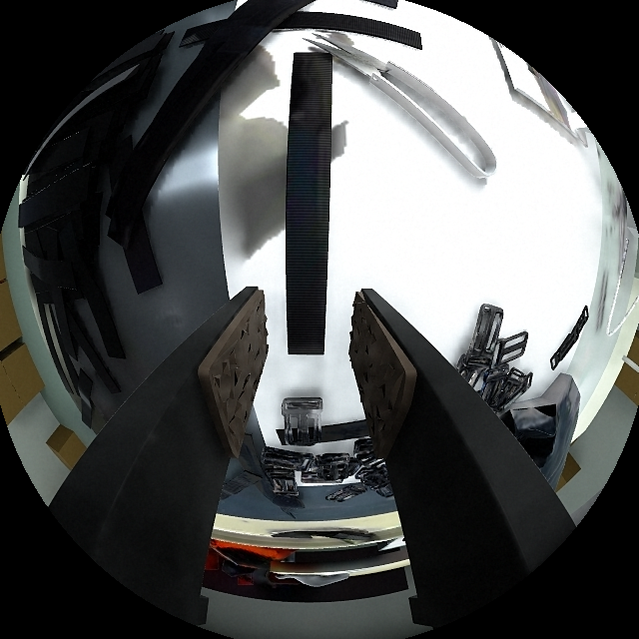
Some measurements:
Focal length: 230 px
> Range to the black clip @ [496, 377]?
115 millimetres
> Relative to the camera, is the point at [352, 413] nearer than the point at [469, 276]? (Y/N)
N
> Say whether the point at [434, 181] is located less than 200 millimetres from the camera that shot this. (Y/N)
Y
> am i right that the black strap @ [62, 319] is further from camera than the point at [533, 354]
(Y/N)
N
